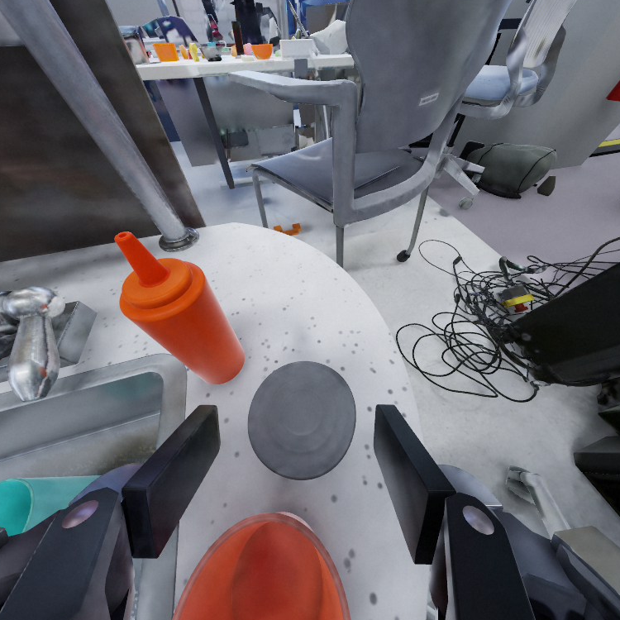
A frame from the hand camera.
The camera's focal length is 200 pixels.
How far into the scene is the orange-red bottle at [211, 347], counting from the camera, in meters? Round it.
0.11m
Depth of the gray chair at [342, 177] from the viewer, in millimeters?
439mm
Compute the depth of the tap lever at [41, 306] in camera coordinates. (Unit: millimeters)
134mm
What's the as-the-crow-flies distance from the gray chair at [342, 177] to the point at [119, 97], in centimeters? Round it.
38cm
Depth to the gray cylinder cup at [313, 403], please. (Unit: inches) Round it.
3in
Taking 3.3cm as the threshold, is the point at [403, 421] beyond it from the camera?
Yes
